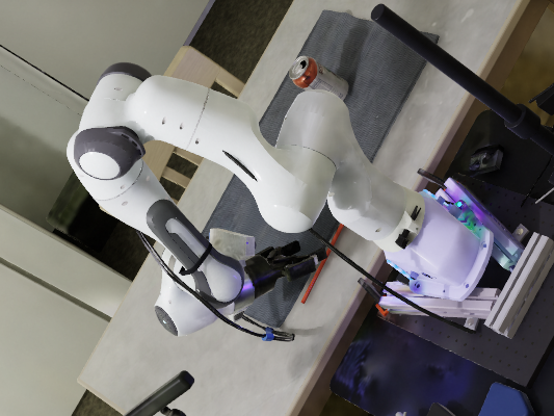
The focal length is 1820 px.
As far as I can tell, the spot at pixel column 316, row 1 is 403 centimetres from the camera.
The vector from the spot at pixel column 267, row 330 to the spot at pixel column 501, row 147 has a length of 59 centimetres.
The spot at pixel column 110, row 384 lies at roughly 392 centimetres from the camera.
The photo places the spot at pixel column 501, row 147 at a depth of 334 centimetres.
The 3D distance between the spot at pixel column 484, row 2 and the spot at pixel column 318, row 210 comes to 77 centimetres.
The spot at pixel column 484, row 2 has a depth from the camera of 356 centimetres.
From the viewpoint of this photo, the spot at pixel column 318, row 210 is 301 centimetres away.
The camera is separated from the spot at pixel column 267, row 330 by 353 centimetres.
